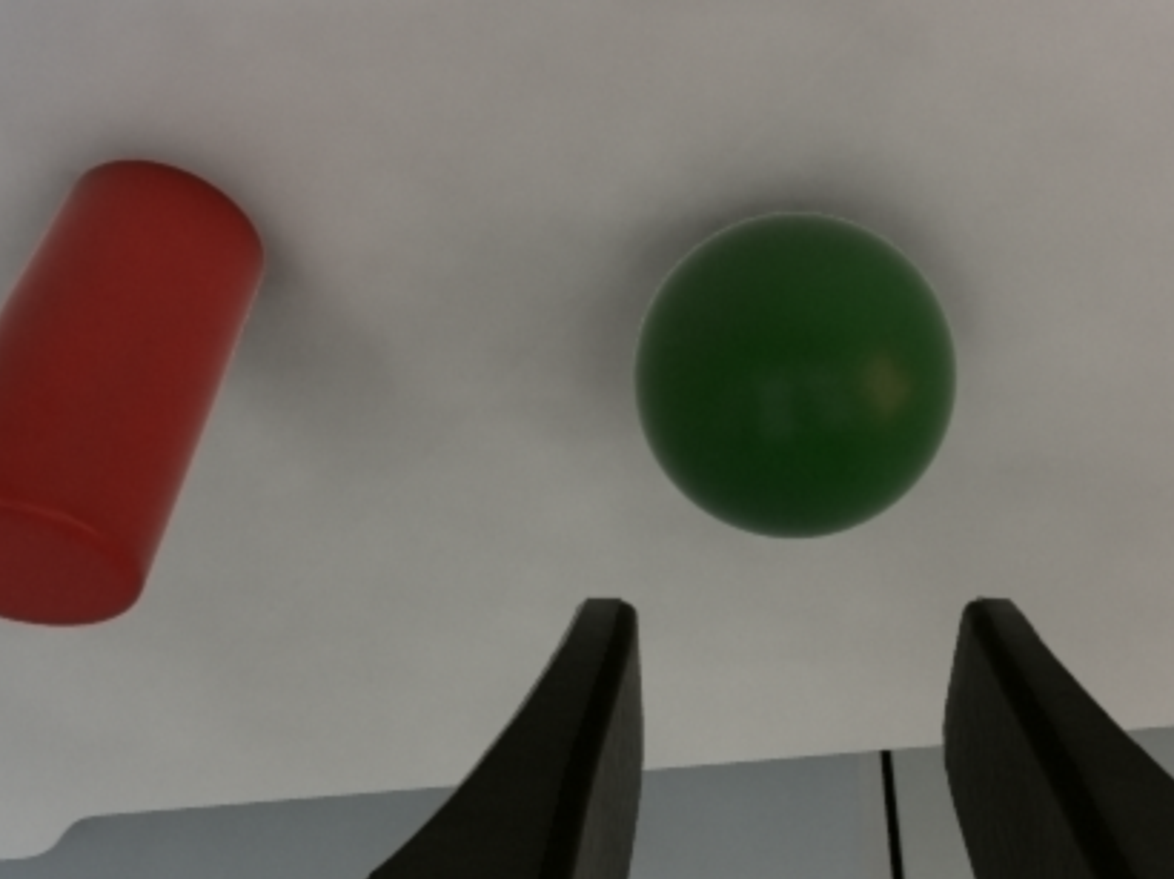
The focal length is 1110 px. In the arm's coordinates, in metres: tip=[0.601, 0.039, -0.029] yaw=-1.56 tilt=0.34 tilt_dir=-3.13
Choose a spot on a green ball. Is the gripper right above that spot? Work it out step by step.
Green ball: pixel (826, 359)
Spot straight below the gripper: (787, 530)
Gap right in the image ≈ 0.003 m
Gap up in the image ≈ 0.024 m
Image right, in the arm's axes = (cos(yaw), sin(yaw)) = (cos(-1.56), sin(-1.56)) = (0.011, -1.000)
Image up, in the arm's axes = (-sin(yaw), cos(yaw)) = (1.000, 0.011)
Move = gap right * image right + gap up * image up = 0.003 * (0.011, -1.000) + 0.024 * (1.000, 0.011) = (0.024, -0.003) m
Target = tip + move = (0.601, 0.039) + (0.024, -0.003) = (0.625, 0.036) m
Length of the move = sqrt(0.024^2 + (-0.003)^2) = 0.024 m
Lined up (within 0.02 m)? 0.024 >= 0.02, so no
